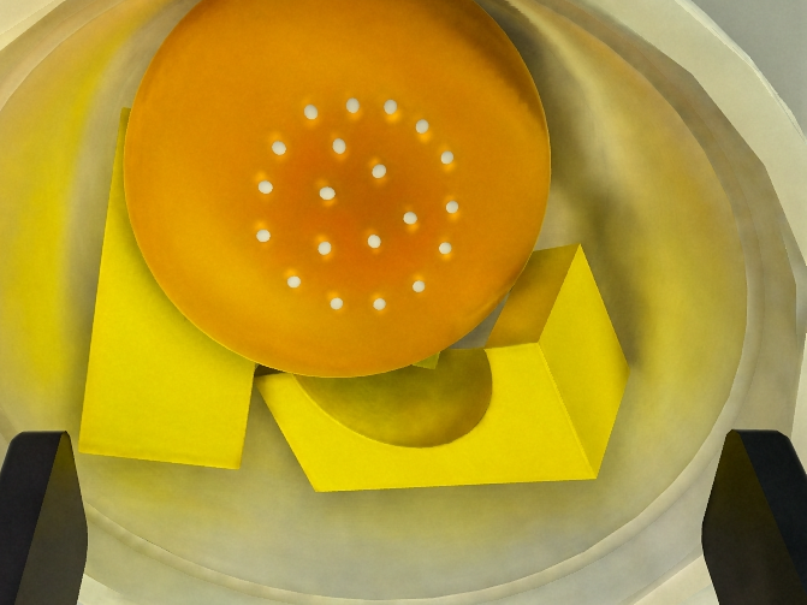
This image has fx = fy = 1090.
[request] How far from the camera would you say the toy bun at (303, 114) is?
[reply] 6.8 inches
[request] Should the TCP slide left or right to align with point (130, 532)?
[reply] left
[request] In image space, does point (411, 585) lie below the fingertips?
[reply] yes
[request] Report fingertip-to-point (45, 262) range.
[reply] 3.7 inches
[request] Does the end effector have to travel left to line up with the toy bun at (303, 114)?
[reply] yes
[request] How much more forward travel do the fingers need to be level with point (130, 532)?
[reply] 1.5 inches
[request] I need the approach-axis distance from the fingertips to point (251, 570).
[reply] 1.5 inches
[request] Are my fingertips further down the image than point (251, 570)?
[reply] no
